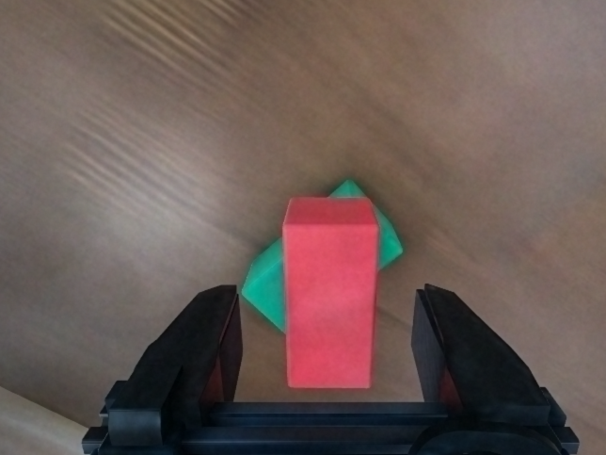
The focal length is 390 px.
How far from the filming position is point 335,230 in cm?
11.6

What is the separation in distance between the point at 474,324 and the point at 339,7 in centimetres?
12.2

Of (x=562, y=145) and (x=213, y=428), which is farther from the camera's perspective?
(x=562, y=145)

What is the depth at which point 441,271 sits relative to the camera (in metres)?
0.185

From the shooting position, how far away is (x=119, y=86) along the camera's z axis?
16.2 centimetres

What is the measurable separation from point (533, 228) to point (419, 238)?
0.169 ft

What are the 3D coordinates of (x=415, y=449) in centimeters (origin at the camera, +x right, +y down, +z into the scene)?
(1.9, 3.8, 6.8)

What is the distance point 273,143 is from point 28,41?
0.103 metres

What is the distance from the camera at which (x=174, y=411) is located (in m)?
0.081

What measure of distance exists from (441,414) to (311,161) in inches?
4.42

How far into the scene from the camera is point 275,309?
162mm

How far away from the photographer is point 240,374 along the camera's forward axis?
0.698 ft

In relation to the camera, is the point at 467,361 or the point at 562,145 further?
the point at 562,145

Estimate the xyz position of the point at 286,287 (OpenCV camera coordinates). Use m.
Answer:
(-0.005, 0.019, 0.124)

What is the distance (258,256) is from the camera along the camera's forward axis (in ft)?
0.613

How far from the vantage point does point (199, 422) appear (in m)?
0.082

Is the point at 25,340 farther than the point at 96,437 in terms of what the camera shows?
Yes

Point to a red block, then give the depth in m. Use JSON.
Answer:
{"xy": [340, 333], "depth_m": 0.129}
